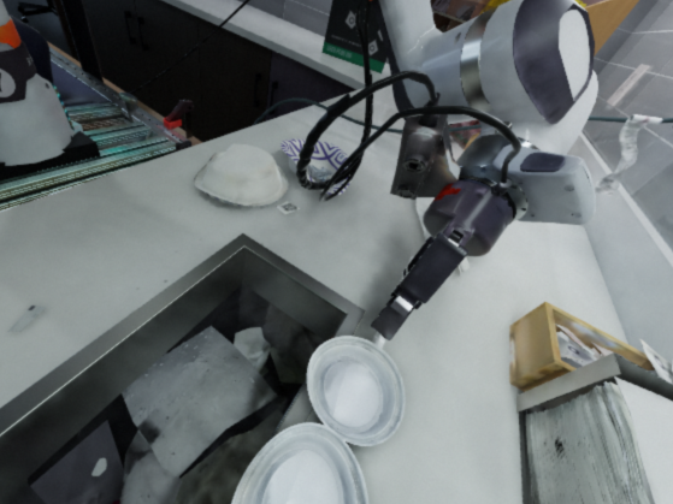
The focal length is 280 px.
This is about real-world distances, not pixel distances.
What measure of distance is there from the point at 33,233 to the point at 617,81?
1617mm

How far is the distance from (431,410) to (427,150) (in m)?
0.25

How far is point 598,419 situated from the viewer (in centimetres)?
22.6

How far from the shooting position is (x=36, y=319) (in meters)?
0.23

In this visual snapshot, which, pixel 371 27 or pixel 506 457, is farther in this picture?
pixel 371 27

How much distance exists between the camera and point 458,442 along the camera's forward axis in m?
0.27

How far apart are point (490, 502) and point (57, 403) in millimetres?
353

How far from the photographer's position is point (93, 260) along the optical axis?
27.9 cm

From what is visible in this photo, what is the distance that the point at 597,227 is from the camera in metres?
0.64

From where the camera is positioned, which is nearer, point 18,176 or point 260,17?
point 18,176

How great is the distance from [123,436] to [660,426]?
24.85 inches

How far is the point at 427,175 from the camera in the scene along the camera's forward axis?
308mm

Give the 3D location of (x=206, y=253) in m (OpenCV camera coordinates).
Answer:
(-0.157, 0.001, 0.325)

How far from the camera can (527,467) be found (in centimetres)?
26.5

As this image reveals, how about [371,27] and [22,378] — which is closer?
[22,378]

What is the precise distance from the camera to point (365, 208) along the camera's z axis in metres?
0.48

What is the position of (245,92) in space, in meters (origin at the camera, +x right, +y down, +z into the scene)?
(-0.477, -0.832, 1.379)
